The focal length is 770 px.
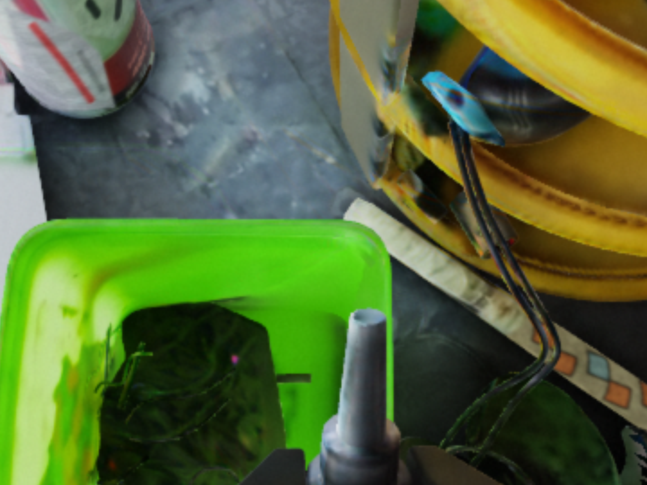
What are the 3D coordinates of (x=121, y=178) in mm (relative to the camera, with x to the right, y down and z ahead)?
(-93, -29, 358)

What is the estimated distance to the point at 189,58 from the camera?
371mm

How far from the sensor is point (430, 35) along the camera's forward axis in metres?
0.256

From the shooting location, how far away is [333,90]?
365 mm

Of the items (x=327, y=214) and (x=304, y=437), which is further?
(x=327, y=214)

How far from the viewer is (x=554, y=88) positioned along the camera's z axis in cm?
16.8

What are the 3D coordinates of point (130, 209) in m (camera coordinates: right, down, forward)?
(-0.088, -0.015, 0.354)

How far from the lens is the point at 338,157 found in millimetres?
358

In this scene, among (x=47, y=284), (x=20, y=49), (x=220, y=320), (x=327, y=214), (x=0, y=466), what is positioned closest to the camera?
(x=0, y=466)

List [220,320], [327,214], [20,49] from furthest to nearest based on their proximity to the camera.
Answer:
[327,214] → [220,320] → [20,49]

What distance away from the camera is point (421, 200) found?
32.3cm

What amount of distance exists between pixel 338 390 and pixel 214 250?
0.354ft

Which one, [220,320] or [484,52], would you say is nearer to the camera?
[484,52]

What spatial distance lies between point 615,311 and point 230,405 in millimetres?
172

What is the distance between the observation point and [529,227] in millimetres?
333

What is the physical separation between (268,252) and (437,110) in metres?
0.071

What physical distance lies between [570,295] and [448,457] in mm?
250

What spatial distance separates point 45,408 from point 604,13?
204mm

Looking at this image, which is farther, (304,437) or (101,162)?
(101,162)

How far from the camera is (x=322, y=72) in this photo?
367 mm

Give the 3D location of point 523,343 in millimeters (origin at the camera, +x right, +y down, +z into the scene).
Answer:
(83, 42, 320)

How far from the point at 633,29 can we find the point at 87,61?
0.220 metres

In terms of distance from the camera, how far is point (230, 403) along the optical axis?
0.965 feet
